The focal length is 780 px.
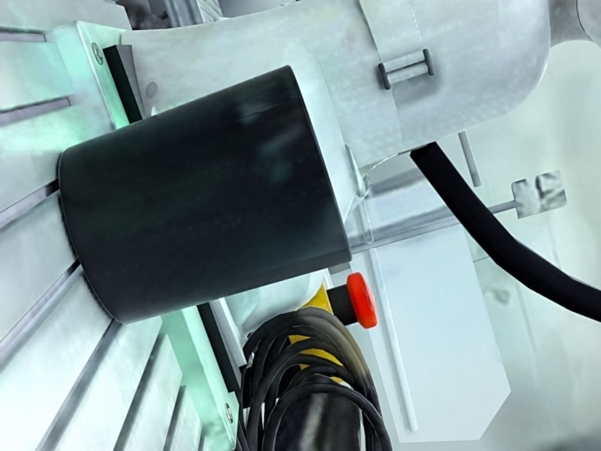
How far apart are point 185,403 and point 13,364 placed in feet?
0.606

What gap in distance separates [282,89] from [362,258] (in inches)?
71.52

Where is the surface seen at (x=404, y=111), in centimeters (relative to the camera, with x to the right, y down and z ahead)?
(6.1, -6.7, 45.4)

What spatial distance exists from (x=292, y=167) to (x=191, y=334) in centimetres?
14.8

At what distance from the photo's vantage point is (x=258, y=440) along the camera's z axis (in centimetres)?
47.8

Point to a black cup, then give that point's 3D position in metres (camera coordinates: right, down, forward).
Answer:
(214, 209), at (-0.032, -0.006, 0.291)

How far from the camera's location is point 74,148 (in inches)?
12.44

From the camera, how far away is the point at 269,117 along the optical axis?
294mm

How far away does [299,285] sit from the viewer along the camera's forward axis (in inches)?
18.61

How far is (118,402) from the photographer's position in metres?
0.293

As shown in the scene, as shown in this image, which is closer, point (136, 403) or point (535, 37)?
point (136, 403)

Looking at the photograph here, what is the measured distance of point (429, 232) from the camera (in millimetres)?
2095

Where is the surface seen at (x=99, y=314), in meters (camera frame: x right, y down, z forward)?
(-0.079, 0.035, 0.304)

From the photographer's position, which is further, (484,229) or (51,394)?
(484,229)

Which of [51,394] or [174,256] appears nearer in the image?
[51,394]

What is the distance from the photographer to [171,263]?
0.298 metres

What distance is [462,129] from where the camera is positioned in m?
0.487

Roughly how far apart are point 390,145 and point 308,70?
0.236ft
